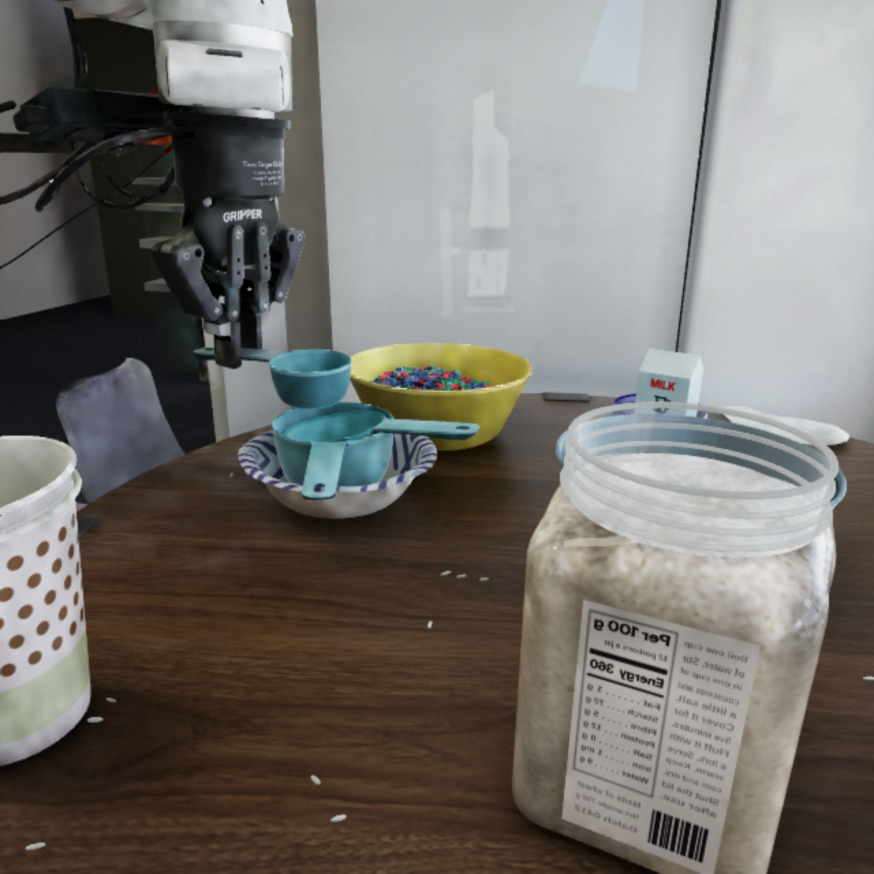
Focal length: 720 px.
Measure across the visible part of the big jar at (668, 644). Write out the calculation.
True span ~ 17.4 cm
Opposite edges: (636, 864), (703, 405)
Span in pixels = sqrt((703 - 636)**2 + (864 - 405)**2) = 464 px
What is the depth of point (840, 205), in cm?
167.0
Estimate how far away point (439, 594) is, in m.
0.430
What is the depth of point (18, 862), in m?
0.262
